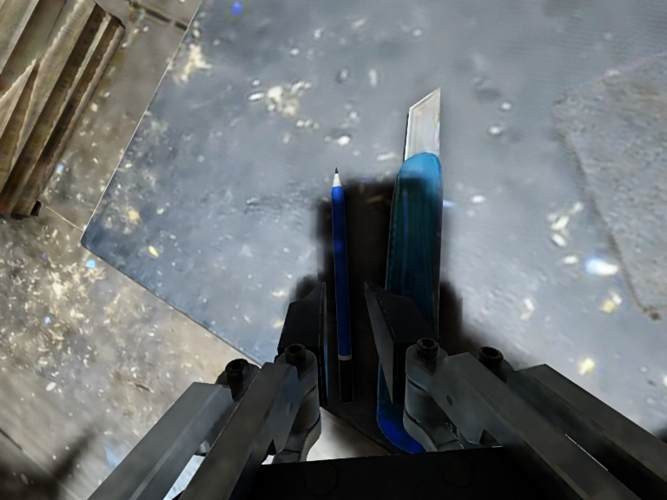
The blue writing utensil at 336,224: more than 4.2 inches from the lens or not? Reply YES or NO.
YES
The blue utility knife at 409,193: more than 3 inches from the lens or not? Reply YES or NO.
YES
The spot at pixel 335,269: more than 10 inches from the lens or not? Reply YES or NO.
NO
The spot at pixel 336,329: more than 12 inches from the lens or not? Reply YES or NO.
NO
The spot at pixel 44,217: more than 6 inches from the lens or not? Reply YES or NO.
YES
